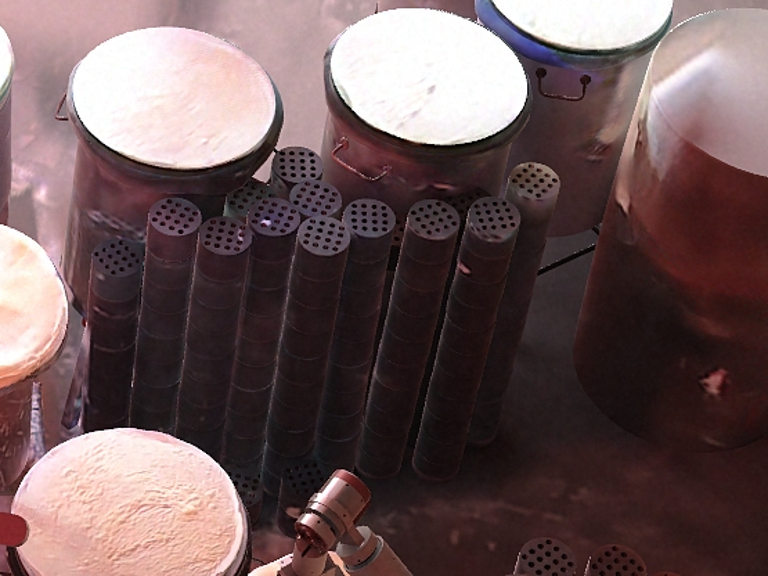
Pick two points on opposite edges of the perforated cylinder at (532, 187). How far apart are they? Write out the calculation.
Real span ≈ 12.5 cm
Edges: (523, 225), (539, 163)
Span in pixels = √((539 - 523)² + (225 - 163)²) = 64 px
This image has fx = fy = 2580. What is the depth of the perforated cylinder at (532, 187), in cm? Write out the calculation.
Distance from the camera = focal length · real span / span in pixels = 2580 · 12.5 / 64 = 503.9 cm
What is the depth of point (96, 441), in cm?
436.1
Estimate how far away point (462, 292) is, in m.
5.015
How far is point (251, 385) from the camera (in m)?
5.143
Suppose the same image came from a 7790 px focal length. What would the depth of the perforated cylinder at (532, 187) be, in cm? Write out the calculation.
Distance from the camera = focal length · real span / span in pixels = 7790 · 12.5 / 64 = 1521.5 cm
